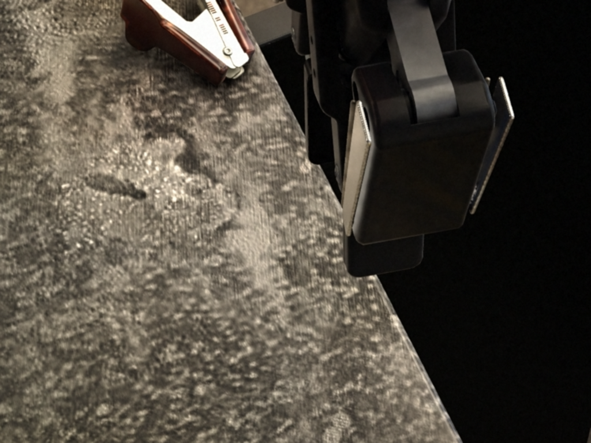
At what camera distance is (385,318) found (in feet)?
1.832

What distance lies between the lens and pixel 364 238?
37.4cm

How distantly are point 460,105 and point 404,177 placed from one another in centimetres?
2.4

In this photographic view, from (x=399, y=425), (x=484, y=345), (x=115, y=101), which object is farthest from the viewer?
(x=484, y=345)

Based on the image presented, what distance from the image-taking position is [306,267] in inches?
22.57

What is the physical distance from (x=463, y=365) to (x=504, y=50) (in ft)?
1.004

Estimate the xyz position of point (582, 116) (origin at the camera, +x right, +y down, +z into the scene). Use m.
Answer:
(0.163, -0.060, 0.871)

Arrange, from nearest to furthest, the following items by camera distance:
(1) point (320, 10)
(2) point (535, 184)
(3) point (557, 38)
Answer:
(1) point (320, 10) < (3) point (557, 38) < (2) point (535, 184)

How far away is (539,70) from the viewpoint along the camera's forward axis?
817 mm

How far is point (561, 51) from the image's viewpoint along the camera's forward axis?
2.669 feet

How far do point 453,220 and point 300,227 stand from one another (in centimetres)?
21.3

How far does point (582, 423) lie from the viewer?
1.203 m

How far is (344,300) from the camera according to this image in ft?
1.850

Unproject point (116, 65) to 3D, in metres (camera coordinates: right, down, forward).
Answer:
(-0.074, -0.065, 0.638)

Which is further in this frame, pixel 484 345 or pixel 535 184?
pixel 484 345

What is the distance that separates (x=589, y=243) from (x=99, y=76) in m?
0.451

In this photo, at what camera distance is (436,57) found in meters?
0.337

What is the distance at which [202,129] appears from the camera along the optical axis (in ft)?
2.020

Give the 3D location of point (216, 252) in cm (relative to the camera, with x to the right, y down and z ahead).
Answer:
(-3.0, 1.2, 57.9)

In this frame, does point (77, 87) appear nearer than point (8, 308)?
No

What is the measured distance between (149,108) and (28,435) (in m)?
0.154

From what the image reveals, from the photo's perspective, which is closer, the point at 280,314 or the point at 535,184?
the point at 280,314

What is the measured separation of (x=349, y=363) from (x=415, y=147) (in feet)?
0.736
